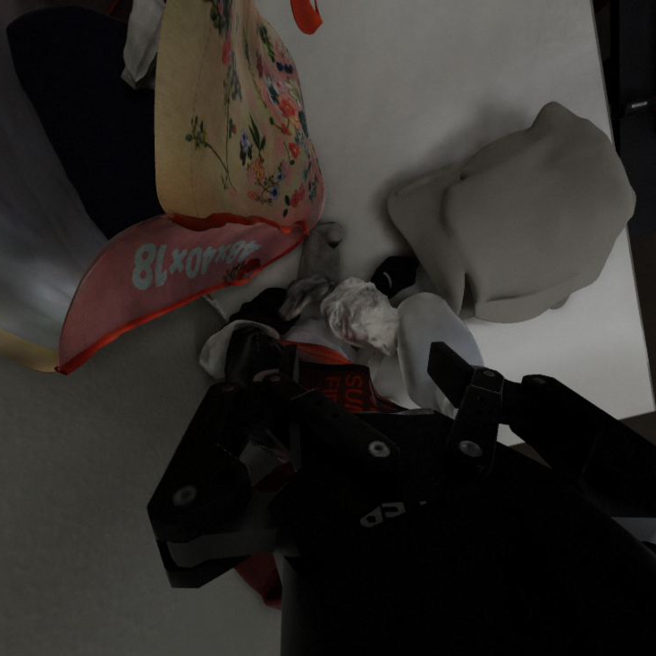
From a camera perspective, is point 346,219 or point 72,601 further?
point 346,219

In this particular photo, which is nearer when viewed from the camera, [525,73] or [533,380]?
[533,380]

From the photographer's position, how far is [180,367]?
0.452m

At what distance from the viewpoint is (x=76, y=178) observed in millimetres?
340

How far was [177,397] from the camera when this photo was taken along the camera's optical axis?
425 mm

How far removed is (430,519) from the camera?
0.041m

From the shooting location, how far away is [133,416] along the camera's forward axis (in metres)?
0.352

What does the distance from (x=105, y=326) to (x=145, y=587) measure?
0.293 metres

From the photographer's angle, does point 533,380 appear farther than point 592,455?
Yes

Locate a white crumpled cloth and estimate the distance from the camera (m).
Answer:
(377, 323), 0.400 m

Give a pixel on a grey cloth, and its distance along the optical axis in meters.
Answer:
(559, 178), 0.371 meters

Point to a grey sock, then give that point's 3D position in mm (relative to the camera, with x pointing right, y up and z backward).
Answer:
(322, 240), at (-13, 162, -502)

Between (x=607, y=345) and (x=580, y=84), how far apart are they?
44.3cm

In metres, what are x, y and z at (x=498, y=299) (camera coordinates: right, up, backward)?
(0.289, 0.048, -0.466)

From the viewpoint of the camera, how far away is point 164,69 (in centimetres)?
14.5

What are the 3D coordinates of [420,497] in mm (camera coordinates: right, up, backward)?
(23, -42, -68)

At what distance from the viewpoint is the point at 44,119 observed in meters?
0.323

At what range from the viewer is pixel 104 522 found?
0.284 metres

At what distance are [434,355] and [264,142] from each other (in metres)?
0.272

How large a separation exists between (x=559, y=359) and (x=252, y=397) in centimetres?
65.9
